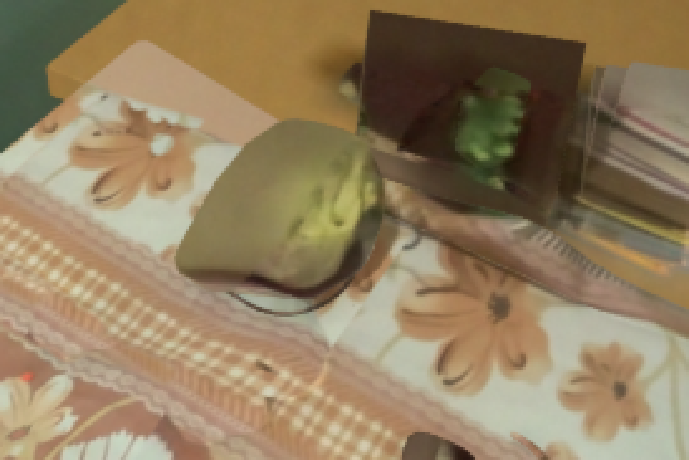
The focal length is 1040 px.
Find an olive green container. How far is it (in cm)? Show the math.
Position in the image: (265, 227)
Edge pixels: (216, 180), (369, 256)
Apparent size = sqrt((369 - 216)**2 + (256 - 180)**2) = 171 px
Actual size ~ 11.7 cm
Depth = focal length * actual size / apparent size = 1040 * 11.7 / 171 = 71.2 cm
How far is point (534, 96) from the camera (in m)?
1.135
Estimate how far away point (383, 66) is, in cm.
117.1
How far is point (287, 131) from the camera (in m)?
0.720
